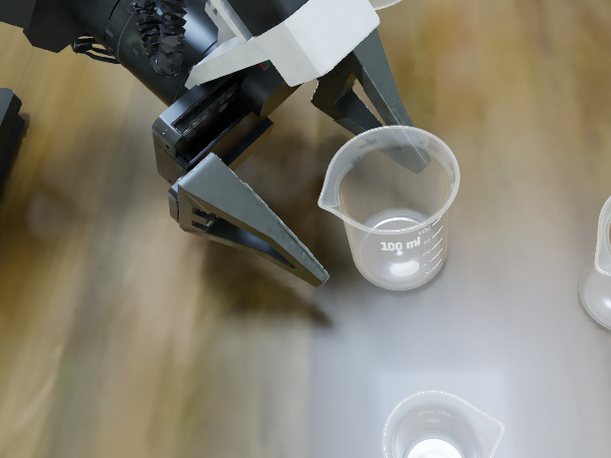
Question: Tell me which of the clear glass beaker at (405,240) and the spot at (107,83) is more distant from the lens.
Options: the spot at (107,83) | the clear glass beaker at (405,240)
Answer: the spot at (107,83)

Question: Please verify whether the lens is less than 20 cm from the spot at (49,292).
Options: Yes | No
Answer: No

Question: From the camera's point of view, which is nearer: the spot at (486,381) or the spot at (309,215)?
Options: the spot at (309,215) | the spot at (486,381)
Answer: the spot at (486,381)

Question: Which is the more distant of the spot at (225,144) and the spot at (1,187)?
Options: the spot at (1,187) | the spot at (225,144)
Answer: the spot at (1,187)

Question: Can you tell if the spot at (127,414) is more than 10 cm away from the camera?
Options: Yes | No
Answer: Yes

